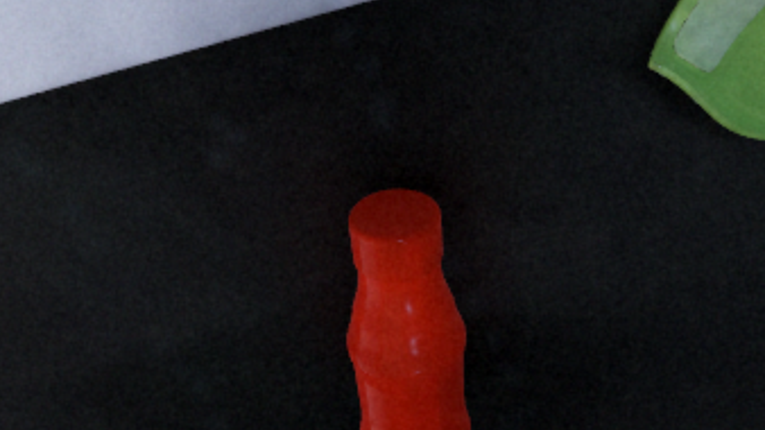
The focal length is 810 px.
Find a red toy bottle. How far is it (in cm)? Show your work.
Position in the image: (426, 428)
Edge pixels: (355, 376), (463, 364)
Span in pixels = sqrt((463 - 355)^2 + (376 - 364)^2) = 109 px
Actual span: about 2.7 cm
Depth = focal length * actual span / span in pixels = 810 * 2.7 / 109 = 20.1 cm
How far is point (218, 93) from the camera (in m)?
0.16
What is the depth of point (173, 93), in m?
0.16
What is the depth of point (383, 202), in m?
0.18
